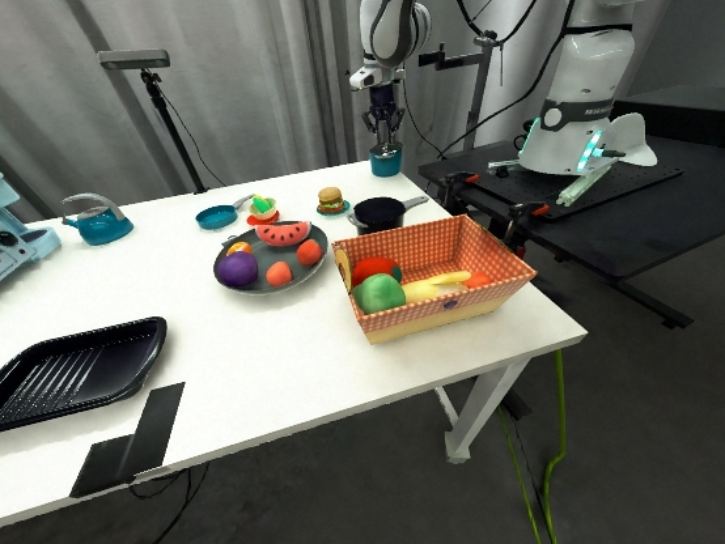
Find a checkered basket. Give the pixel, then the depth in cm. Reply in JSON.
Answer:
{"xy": [411, 253], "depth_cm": 48.9}

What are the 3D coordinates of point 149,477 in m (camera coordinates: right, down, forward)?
(-0.266, 0.255, 0.307)

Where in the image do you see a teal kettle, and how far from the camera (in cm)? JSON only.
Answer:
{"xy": [107, 229], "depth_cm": 67.7}

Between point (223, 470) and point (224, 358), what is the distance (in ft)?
2.72

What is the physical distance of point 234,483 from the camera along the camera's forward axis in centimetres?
88.6

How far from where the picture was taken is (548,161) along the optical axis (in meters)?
0.59

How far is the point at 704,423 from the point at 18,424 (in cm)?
181.1

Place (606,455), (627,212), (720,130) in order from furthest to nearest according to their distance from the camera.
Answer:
(606,455) → (720,130) → (627,212)

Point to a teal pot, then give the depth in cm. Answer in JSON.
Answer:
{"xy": [390, 166], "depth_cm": 85.6}

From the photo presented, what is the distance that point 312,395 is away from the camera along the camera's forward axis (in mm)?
349

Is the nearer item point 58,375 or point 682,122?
point 58,375

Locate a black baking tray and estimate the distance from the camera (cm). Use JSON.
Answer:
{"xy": [13, 399], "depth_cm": 36.5}

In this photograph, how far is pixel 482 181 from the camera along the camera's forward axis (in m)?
0.69

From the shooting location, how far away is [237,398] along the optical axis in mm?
351

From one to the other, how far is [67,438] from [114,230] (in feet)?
1.95

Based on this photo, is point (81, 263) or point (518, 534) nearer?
point (81, 263)

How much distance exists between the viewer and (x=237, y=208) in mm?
768

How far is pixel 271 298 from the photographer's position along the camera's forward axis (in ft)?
1.60

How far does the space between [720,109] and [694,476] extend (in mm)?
1116

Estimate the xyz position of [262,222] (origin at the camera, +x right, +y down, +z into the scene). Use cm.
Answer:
(-29.5, -14.3, 70.8)

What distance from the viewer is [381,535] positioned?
78.3cm

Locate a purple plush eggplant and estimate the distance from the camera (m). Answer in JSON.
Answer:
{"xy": [234, 264], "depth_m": 0.472}
